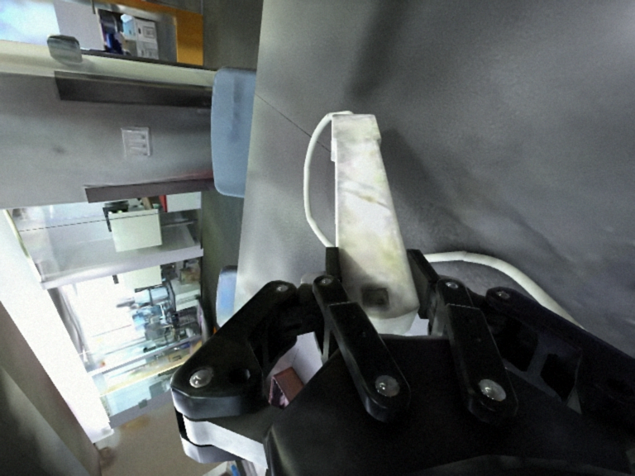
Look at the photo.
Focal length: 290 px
what depth is the spot at pixel column 456, row 229 at
(in centimetres) Tell me briefly. Answer: Maybe 30.7 cm.
Checking: how far is the spot at pixel column 264, row 244 from my camera right now? (in centimetres) Tell me briefly. Answer: Somewhere near 70.5 cm.
Of the spot at pixel column 264, row 215 and the spot at pixel column 159, row 86, which sits deeper in the scene? Tell me briefly. Answer: The spot at pixel column 159, row 86 is deeper.
Report the depth difference of the spot at pixel column 73, row 54 with respect to the spot at pixel column 313, row 202. (in centimetres) Tell me briefly. Answer: Just about 84.2 cm.
Please determine how far apart the spot at pixel column 456, row 229 and the spot at pixel column 264, row 215 are. (in centimetres) Tell me briefly. Answer: 45.8 cm
